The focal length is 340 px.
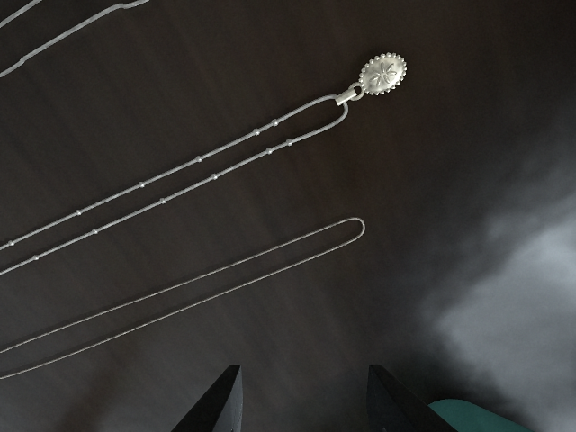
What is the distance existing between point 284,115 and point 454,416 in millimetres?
163

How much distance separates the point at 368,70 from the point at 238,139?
0.051 metres

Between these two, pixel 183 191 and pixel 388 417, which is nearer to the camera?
pixel 388 417

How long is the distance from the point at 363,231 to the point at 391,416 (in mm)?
76

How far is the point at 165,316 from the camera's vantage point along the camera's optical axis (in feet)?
0.537

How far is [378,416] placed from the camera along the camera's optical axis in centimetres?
8.2

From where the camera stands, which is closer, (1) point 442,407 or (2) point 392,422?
(2) point 392,422

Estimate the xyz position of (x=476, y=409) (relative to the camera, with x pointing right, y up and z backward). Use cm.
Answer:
(9.5, -9.8, -17.1)

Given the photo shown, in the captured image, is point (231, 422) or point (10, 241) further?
point (10, 241)

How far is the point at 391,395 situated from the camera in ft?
0.237

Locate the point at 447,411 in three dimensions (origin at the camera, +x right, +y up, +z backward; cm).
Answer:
(7.9, -9.7, -16.8)

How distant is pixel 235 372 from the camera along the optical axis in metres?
0.084

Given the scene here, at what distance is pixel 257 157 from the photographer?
12.8cm

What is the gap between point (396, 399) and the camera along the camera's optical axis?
0.070 m

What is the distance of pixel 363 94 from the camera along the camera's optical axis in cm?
11.7

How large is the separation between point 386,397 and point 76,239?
0.139m

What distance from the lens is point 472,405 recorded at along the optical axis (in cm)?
17.2
